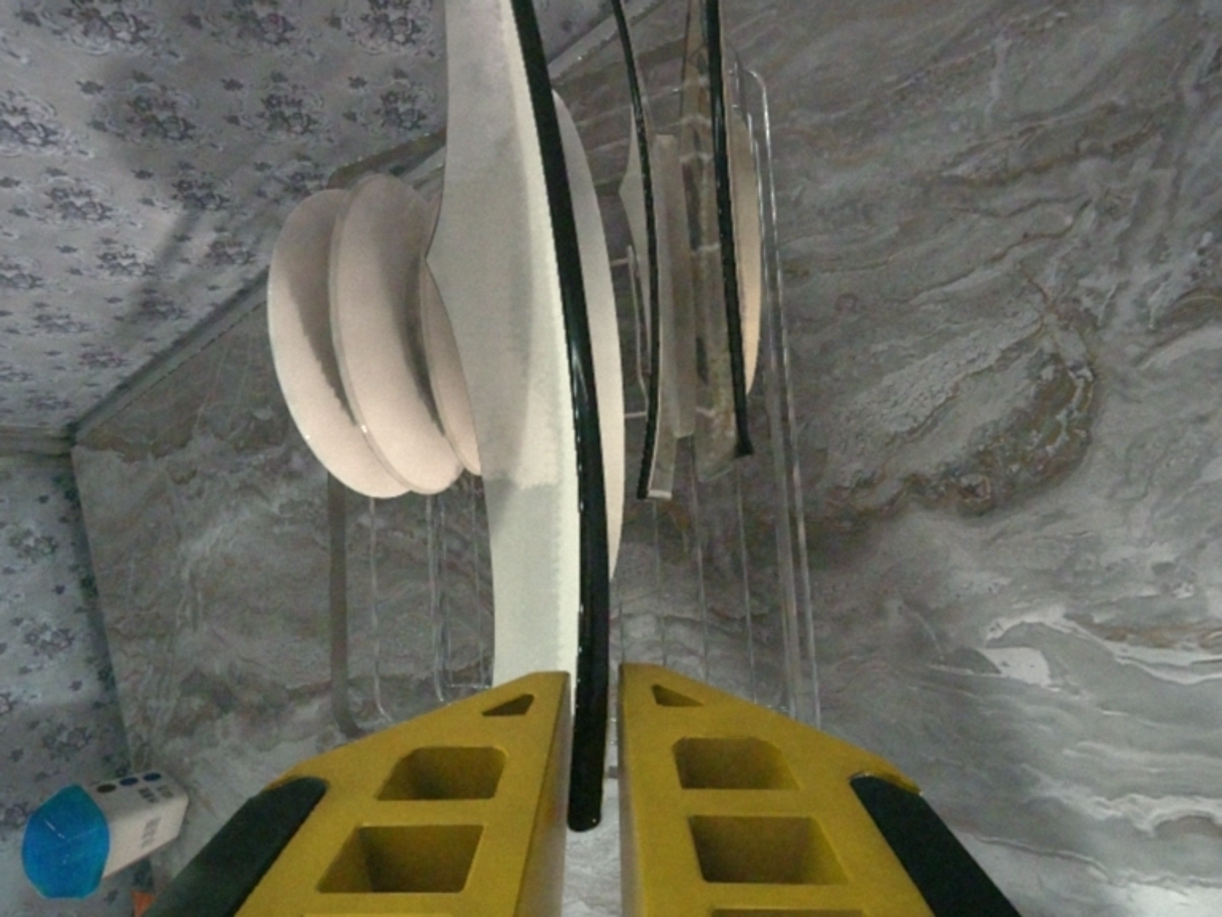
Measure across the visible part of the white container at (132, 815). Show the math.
Real size ≈ 7.9 cm
Edges: (128, 777), (149, 854)
Size in the image = √((149 − 128)² + (854 − 777)²) = 80 px
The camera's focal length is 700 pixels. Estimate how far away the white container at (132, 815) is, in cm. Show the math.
Depth = focal length × real size ÷ size in the image = 700 × 7.9 ÷ 80 = 69.1 cm
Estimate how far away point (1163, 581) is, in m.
0.367
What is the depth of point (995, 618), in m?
0.401
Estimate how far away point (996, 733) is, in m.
0.399
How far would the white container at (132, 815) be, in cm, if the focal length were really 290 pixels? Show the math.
Depth = focal length × real size ÷ size in the image = 290 × 7.9 ÷ 80 = 28.6 cm
